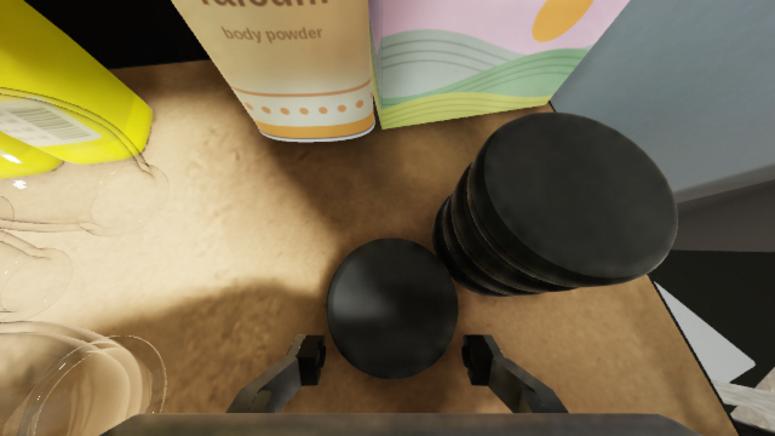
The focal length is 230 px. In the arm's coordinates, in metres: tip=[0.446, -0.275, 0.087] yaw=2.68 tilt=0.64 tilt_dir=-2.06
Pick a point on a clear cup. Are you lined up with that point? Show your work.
Clear cup: at (79, 155)
Going straight down, the gripper lands at: (393, 340)
Error right in the image ≈ -0.164 m
Error up in the image ≈ 0.092 m
Image right, in the arm's axes = (cos(yaw), sin(yaw)) = (cos(2.68), sin(2.68)) = (-0.895, 0.445)
Image up, in the arm's axes = (-sin(yaw), cos(yaw)) = (-0.445, -0.895)
Move = error right × image right + error up × image up = -0.164 × (-0.895, 0.445) + 0.092 × (-0.445, -0.895) = (0.106, -0.155) m
Goal = tip + move = (0.446, -0.275) + (0.106, -0.155) = (0.552, -0.430) m
Distance to move = √(0.106² + (-0.155)²) = 0.188 m
Lined up (within 0.02 m)? 0.188 ≥ 0.02, so no
